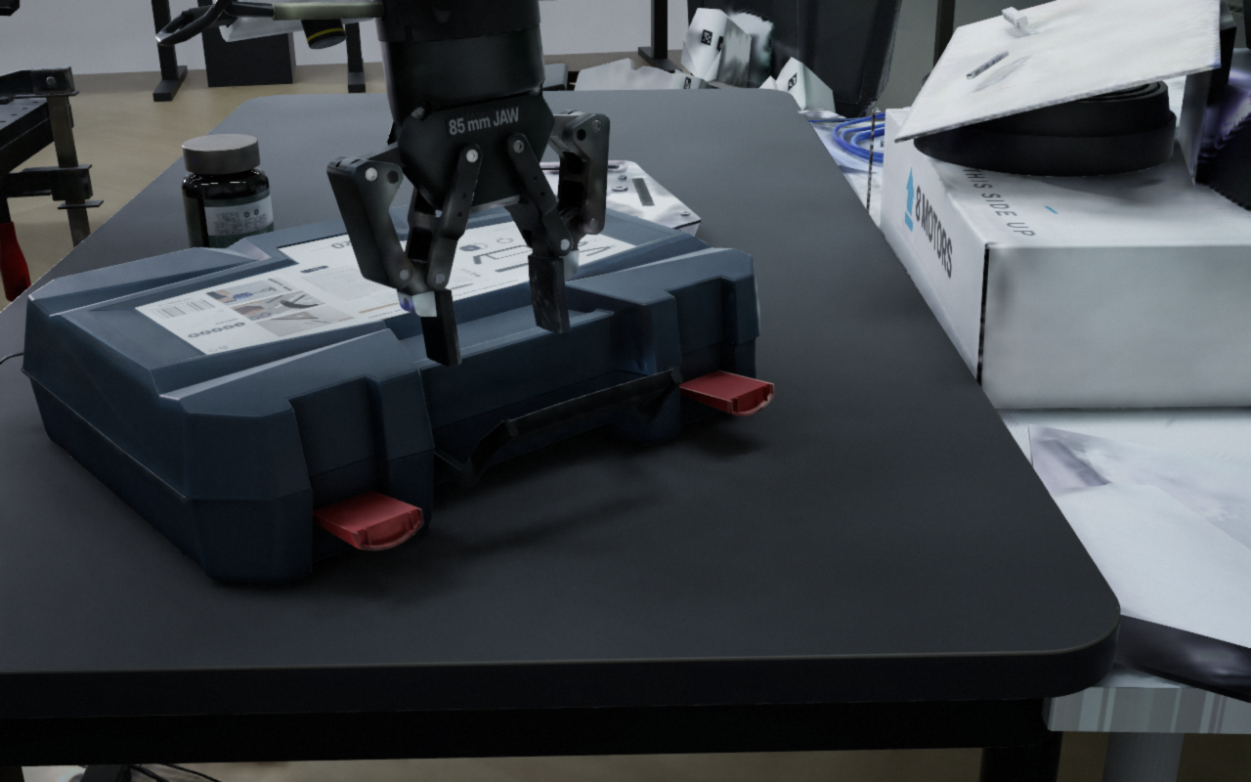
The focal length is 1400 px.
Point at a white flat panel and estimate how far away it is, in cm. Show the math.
Pixel: (1183, 34)
Edge pixels: (925, 81), (1219, 13)
Span in the image = sqrt((1219 - 925)^2 + (81 - 13)^2) = 302 px
True span ≈ 21.3 cm
Depth = focal length * true span / span in the image = 1400 * 21.3 / 302 = 98.7 cm
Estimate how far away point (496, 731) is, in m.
0.656
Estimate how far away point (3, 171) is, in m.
1.229
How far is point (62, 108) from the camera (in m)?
1.349
